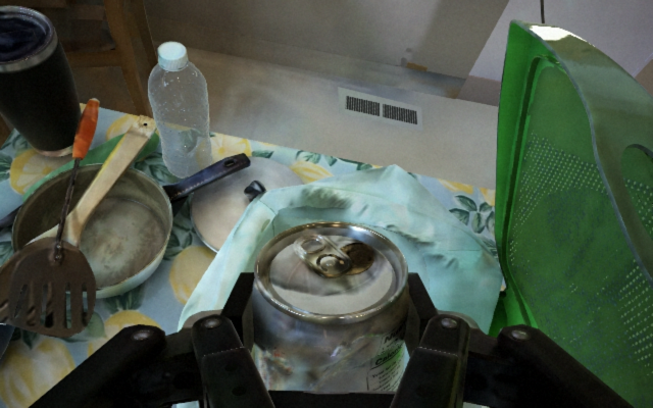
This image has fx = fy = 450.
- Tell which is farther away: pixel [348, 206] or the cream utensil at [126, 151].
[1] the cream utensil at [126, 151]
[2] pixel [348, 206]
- [1] the cream utensil at [126, 151]
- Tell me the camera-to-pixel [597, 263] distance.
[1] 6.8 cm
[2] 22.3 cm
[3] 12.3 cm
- [2] 22.3 cm
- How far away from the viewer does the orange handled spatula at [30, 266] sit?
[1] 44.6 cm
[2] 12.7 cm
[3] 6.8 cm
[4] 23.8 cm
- [1] 44.6 cm
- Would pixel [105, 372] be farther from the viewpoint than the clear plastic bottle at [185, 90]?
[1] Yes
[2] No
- [2] No
